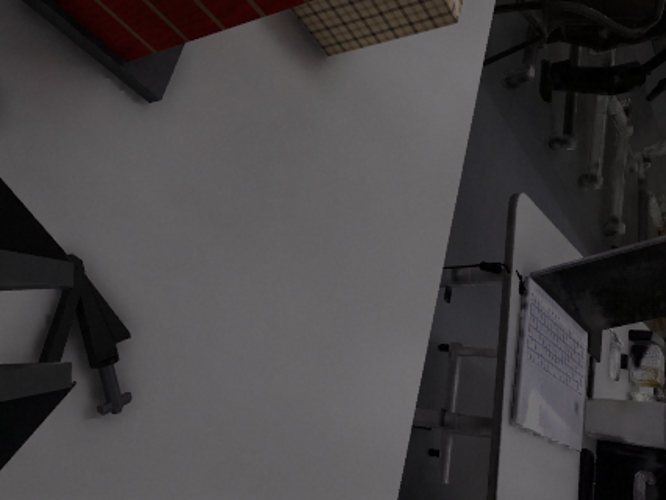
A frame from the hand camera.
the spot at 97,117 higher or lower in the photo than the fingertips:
Higher
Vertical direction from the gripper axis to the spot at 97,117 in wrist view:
Up
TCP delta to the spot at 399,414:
Right: 0.096 m, down: 0.074 m, forward: 0.377 m
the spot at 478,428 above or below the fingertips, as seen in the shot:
Below
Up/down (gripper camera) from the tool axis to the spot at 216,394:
Down
